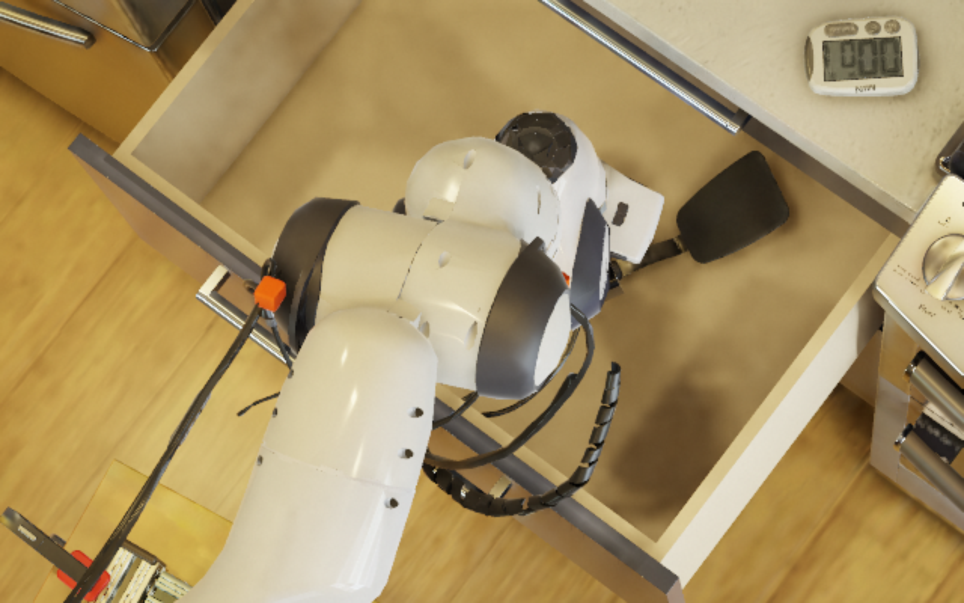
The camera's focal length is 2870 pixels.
Teleop here, how wide is the digital kitchen timer at (877, 68) so I can set the jaws (m)?
0.06 m

length the digital kitchen timer at (877, 68) please
Answer in m.
0.09 m

How far does the camera sit from the dark spatula at (704, 222) (m)?
2.76 m

